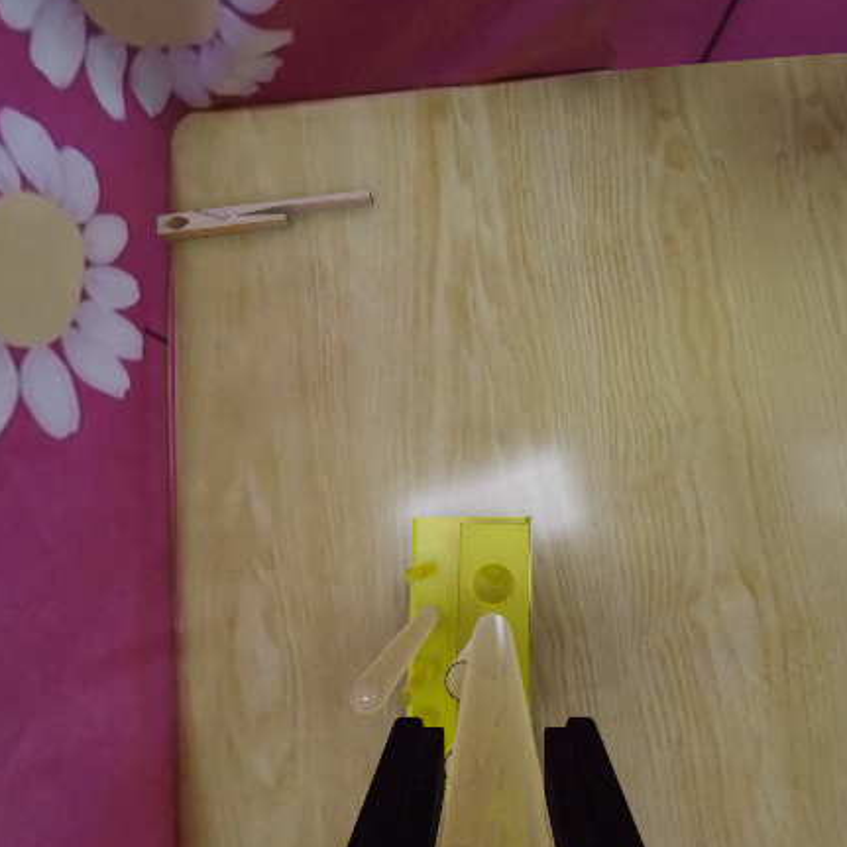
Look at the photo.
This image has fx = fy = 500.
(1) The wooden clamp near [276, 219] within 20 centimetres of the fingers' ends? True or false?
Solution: false
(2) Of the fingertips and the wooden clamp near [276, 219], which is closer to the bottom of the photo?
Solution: the fingertips
